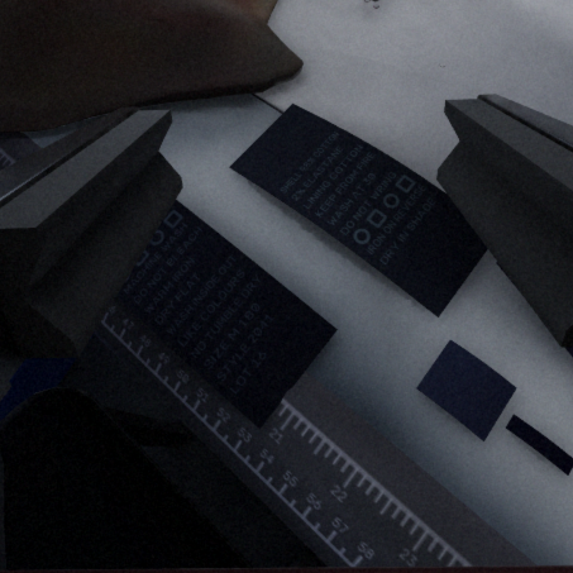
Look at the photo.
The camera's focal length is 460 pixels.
The gap between the jaw tips and the dark rectangular label at (190, 266) is about 0.070m.
I need to move sideways to line up with pixel (213, 237), and the move is 0.033m to the left.
Measured against the claw, pixel (43, 415) lies left.
The distance from the camera to pixel (213, 237) is 0.164m.
The approach-axis offset between the TCP and pixel (43, 415) is 0.179m.
Aiming the end effector at pixel (43, 415) requires, in the camera image, a move down.
